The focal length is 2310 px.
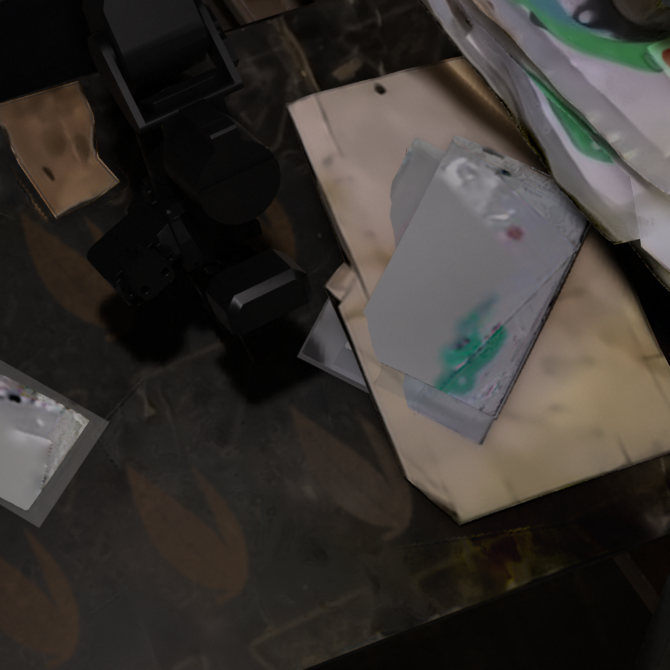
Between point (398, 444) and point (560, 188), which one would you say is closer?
point (560, 188)

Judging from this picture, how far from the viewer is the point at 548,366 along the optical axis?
5.719 feet

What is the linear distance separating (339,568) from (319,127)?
1.155 feet

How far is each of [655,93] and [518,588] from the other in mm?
425

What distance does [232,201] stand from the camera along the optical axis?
1.476 metres

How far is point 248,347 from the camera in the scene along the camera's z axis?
5.294 feet

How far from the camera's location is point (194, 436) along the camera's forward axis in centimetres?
169.9

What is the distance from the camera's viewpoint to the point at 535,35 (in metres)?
1.449

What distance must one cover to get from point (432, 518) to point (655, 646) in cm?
39.0

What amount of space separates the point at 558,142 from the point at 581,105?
38 mm

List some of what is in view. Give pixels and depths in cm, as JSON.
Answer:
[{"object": "white gasket packet", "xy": [413, 170], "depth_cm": 178.6}, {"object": "brown cardboard scrap", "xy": [70, 155], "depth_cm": 177.5}]

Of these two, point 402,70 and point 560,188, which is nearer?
point 560,188

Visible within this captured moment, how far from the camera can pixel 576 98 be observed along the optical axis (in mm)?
1424

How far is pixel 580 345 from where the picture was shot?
1.754m

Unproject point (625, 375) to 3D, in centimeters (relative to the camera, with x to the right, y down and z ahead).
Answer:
(22.0, 3.0, 175.0)

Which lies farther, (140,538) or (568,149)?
(140,538)

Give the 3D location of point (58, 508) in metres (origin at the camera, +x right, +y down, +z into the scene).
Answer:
(-0.200, 0.125, 1.669)

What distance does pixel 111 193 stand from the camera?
5.802 feet
